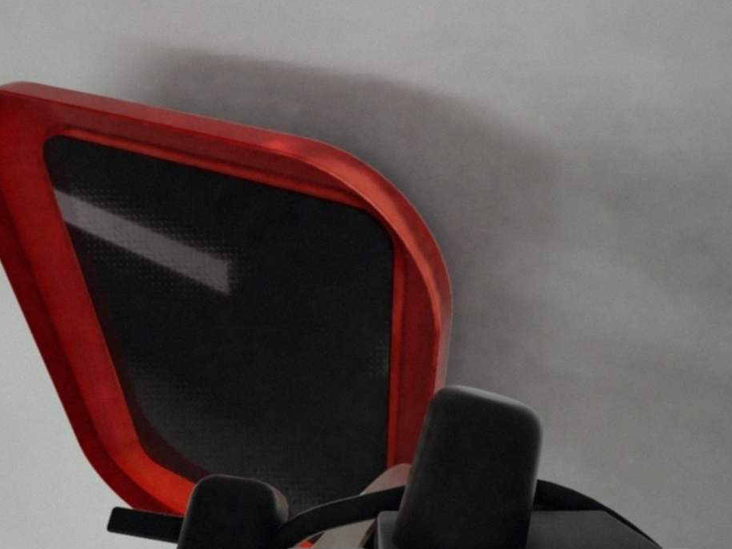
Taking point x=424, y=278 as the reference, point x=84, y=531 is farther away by 22.8 cm.
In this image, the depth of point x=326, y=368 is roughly 9.5 cm.
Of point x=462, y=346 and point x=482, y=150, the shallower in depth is point x=482, y=150.
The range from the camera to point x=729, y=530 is 10.9 cm.
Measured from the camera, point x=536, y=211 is 9.4 cm away.
